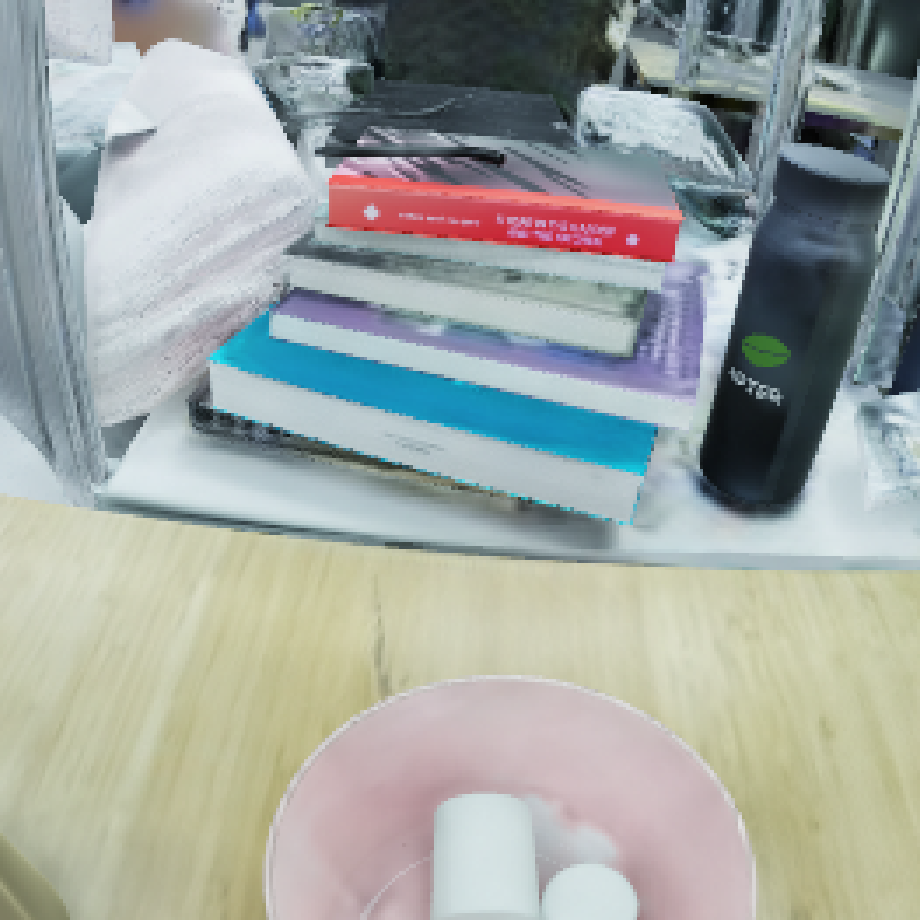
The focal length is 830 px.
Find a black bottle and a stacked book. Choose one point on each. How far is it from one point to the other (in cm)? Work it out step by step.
Black bottle: pixel (767, 453), depth ≈ 50.1 cm
Stacked book: pixel (487, 257), depth ≈ 54.2 cm
Offset in the image plane ≈ 21.6 cm
Depth offset = 54.2 - 50.1 = 4.1 cm
Distance = √(offset in the image plane² + depth offset²) = √(21.6² + 4.1²) = 22.0 cm
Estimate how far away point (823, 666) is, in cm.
34.9
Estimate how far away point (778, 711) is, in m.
0.33
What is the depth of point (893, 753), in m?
0.30
